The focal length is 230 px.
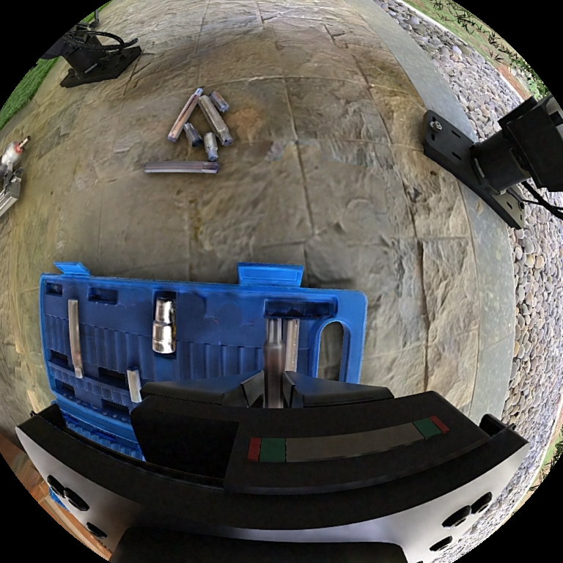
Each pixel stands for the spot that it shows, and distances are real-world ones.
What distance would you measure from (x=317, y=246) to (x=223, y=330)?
0.320 ft

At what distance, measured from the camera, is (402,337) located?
7.09 inches

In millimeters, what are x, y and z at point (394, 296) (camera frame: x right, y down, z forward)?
(98, 13, 180)

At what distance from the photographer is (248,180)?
17.9cm

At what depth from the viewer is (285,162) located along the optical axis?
0.181 metres

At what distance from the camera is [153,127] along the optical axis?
0.576 feet

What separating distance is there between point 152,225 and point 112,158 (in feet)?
0.366

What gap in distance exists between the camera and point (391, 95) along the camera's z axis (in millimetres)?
191

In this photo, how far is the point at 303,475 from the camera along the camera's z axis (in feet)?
0.073

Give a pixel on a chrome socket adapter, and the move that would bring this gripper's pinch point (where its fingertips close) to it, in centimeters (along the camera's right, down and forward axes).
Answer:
(166, 342), offset (-7.7, -1.1, 2.8)

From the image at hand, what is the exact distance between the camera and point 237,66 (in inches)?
7.16

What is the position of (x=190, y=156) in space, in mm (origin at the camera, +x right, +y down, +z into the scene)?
(-85, -117, 178)

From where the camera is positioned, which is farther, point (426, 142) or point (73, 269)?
point (426, 142)

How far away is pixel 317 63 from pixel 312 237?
238mm

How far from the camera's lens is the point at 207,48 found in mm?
185

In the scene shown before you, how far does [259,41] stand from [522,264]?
0.668 metres

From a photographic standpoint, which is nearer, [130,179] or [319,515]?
[319,515]
